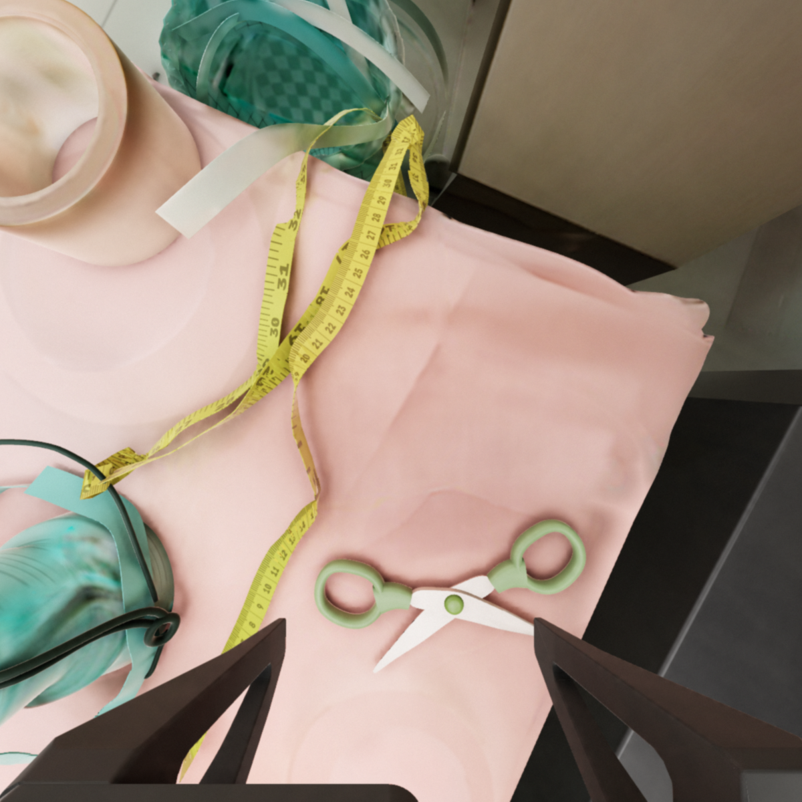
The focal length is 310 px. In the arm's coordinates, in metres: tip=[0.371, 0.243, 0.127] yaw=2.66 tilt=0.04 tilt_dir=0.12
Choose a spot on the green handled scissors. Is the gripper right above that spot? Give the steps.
Green handled scissors: at (437, 611)
Spot straight below the gripper: (408, 566)
Error right in the picture ≈ 0.015 m
Error up in the picture ≈ -0.020 m
Picture right, in the arm's axes = (cos(yaw), sin(yaw)) = (cos(2.66), sin(2.66)) = (-0.886, 0.463)
Picture up, in the arm's axes = (-sin(yaw), cos(yaw)) = (-0.463, -0.886)
Move = error right · picture right + error up · picture up = 0.015 · (-0.886, 0.463) + (-0.020) · (-0.463, -0.886) = (-0.004, 0.025) m
Goal = tip + move = (0.371, 0.243) + (-0.004, 0.025) = (0.367, 0.268) m
Length of the move = √((-0.004)² + 0.025²) = 0.025 m
Lined up (within 0.02 m)? 0.025 ≥ 0.02, so no
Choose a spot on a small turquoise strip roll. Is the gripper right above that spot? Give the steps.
Small turquoise strip roll: at (113, 590)
Spot straight below the gripper: (408, 566)
Error right in the picture ≈ -0.145 m
Error up in the picture ≈ -0.001 m
Picture right, in the arm's axes = (cos(yaw), sin(yaw)) = (cos(2.66), sin(2.66)) = (-0.886, 0.463)
Picture up, in the arm's axes = (-sin(yaw), cos(yaw)) = (-0.463, -0.886)
Move = error right · picture right + error up · picture up = -0.145 · (-0.886, 0.463) + (-0.001) · (-0.463, -0.886) = (0.129, -0.066) m
Goal = tip + move = (0.371, 0.243) + (0.129, -0.066) = (0.500, 0.177) m
Length of the move = √(0.129² + (-0.066)²) = 0.145 m
Lined up (within 0.02 m)? 0.145 ≥ 0.02, so no
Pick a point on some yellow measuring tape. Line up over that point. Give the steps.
Yellow measuring tape: at (364, 242)
Spot straight below the gripper: (408, 566)
Error right in the picture ≈ -0.024 m
Error up in the picture ≈ 0.170 m
Picture right, in the arm's axes = (cos(yaw), sin(yaw)) = (cos(2.66), sin(2.66)) = (-0.886, 0.463)
Picture up, in the arm's axes = (-sin(yaw), cos(yaw)) = (-0.463, -0.886)
Move = error right · picture right + error up · picture up = -0.024 · (-0.886, 0.463) + 0.170 · (-0.463, -0.886) = (-0.057, -0.162) m
Goal = tip + move = (0.371, 0.243) + (-0.057, -0.162) = (0.314, 0.081) m
Length of the move = √((-0.057)² + (-0.162)²) = 0.172 m
Already lined up (within 0.02 m)? 0.172 ≥ 0.02, so no
